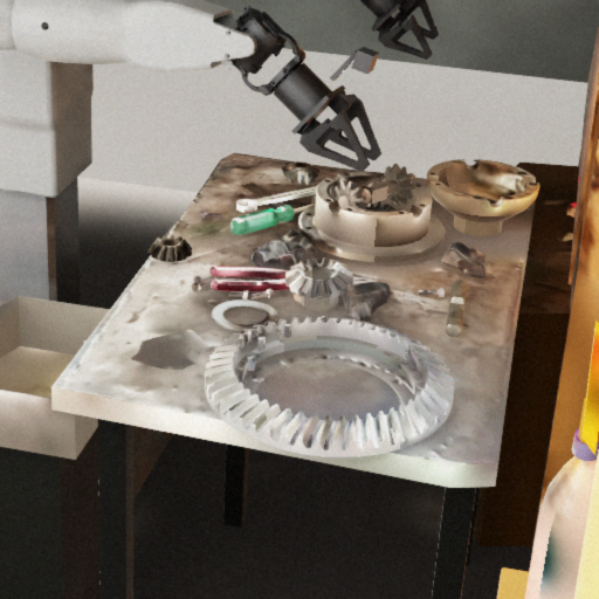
> How far into the scene is the notched metal shaft located at <456, 325>, counting from the camera?
About 172 cm
> So is the metallic round housing located at <507, 191> further from the camera than 93 cm, would you say? (Y/N)
Y
> What's the range from the camera to the pinion gear located at <164, 254>?
About 187 cm
> Need the farther of the flat washer located at <273, 315> and the ring gear located at <425, 405> from the camera.
The flat washer
> ok so the surface at <459, 185> and the surface at <300, 428>, which one is further away from the camera in this shot
The surface at <459, 185>
> Would you say the surface at <139, 63> lies more than 100 cm from where the camera is? (Y/N)
Y
> Estimate the distance between the camera and the surface at <579, 412>.
About 233 cm
